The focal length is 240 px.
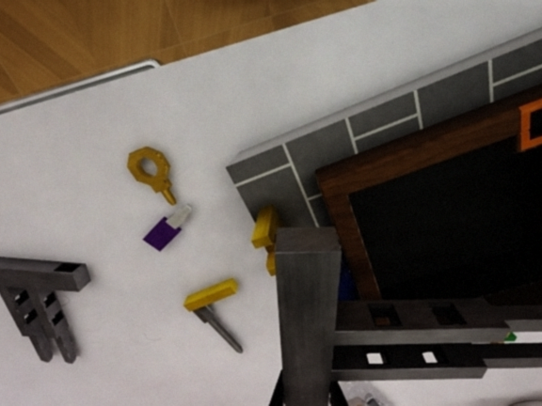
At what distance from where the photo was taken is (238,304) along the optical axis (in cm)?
24.0

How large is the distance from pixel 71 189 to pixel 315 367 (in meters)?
0.21

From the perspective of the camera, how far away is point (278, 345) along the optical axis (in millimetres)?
262

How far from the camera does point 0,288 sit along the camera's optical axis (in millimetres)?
232

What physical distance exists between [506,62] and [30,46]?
4.065 ft

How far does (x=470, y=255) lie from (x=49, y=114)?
1.093 feet

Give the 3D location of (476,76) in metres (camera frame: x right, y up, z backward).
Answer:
(0.102, 0.062, -0.107)

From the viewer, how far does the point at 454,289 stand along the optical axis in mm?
178

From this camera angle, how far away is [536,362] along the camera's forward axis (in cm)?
9.0

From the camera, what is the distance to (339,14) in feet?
0.45

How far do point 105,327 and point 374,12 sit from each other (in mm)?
355

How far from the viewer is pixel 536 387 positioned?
0.27 meters

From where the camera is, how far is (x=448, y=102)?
4.45 inches

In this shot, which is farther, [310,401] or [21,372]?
[21,372]

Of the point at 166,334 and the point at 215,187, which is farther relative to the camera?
the point at 166,334

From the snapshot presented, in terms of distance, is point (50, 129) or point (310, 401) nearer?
point (310, 401)

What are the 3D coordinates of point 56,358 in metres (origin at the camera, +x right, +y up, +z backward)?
(-0.233, -0.173, -0.295)
